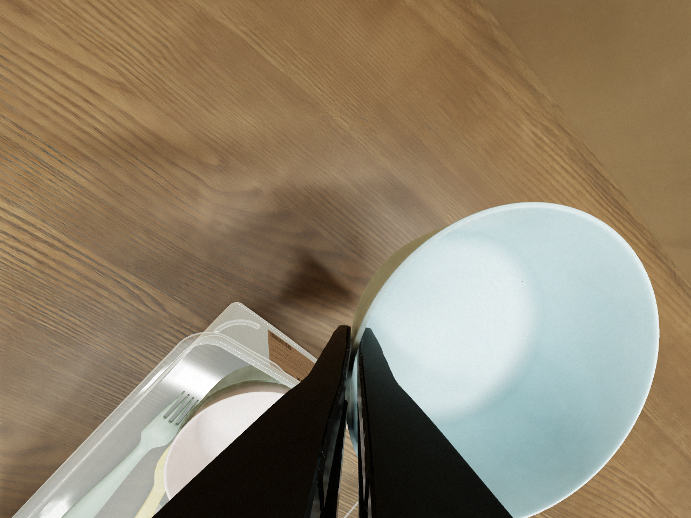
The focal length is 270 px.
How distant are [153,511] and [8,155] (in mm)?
316

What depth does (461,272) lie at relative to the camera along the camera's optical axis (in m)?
0.131

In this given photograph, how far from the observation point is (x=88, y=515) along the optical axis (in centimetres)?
23.3

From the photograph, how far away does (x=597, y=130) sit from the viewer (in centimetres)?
27.8

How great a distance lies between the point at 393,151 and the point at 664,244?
1.269ft

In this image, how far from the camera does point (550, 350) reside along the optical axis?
0.132 m

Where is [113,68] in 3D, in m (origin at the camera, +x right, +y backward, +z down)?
(-0.171, -0.197, -0.141)

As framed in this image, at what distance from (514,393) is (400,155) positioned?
208 millimetres

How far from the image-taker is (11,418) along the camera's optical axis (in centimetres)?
21.9

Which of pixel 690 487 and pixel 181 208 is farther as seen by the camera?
pixel 690 487

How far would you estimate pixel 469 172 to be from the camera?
10.74 inches

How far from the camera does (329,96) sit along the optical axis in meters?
0.232

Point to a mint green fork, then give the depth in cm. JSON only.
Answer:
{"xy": [151, 434], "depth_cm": 22.9}

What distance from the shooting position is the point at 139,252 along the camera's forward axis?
220mm

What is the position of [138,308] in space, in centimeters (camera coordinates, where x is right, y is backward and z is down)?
(-17.5, -22.6, 4.2)

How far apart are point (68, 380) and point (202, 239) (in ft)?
0.529

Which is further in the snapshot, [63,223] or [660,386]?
[660,386]
